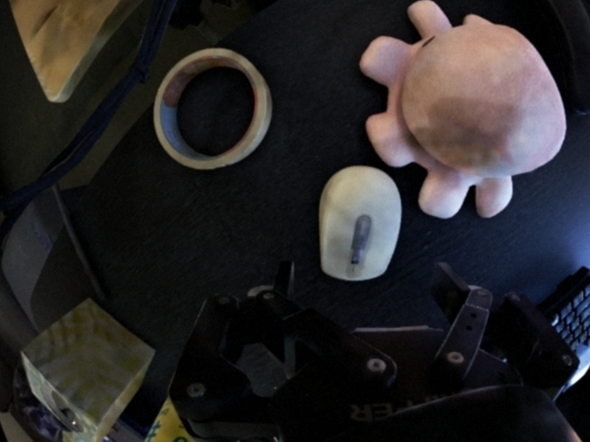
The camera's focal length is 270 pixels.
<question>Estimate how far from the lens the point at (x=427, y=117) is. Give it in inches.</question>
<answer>5.4 inches or so.</answer>
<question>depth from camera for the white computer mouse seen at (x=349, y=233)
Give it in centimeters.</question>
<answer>Around 18.8 centimeters.</answer>
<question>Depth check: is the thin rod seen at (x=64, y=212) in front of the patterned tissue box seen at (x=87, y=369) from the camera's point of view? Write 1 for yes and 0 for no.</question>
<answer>0</answer>
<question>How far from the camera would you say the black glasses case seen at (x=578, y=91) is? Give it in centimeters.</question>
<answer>I'd estimate 13.0 centimeters.</answer>
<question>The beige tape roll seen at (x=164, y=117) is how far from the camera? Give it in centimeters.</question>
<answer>Maybe 18.9 centimeters.</answer>
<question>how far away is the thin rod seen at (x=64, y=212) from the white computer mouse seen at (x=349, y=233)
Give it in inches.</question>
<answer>It's about 12.2 inches.</answer>
